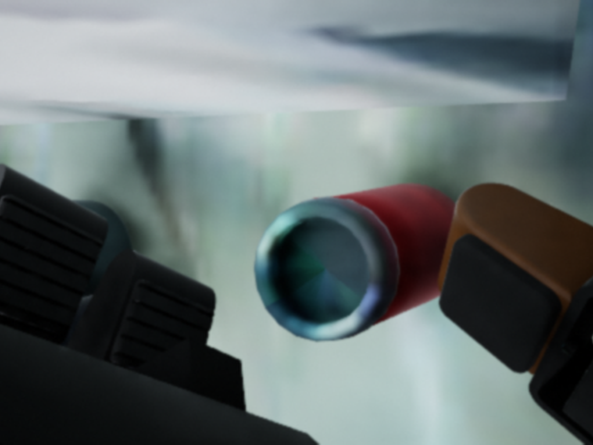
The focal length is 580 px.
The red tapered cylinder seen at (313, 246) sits 12.7 centimetres from the camera.
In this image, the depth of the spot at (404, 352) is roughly 21.0 centimetres.
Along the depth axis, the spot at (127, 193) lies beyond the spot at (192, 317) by 12.8 centimetres.
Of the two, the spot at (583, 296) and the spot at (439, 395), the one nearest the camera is the spot at (583, 296).
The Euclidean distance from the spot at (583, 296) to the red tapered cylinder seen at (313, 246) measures 5.6 centimetres.
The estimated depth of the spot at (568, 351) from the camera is 9.9 centimetres.
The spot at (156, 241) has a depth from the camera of 25.3 centimetres.
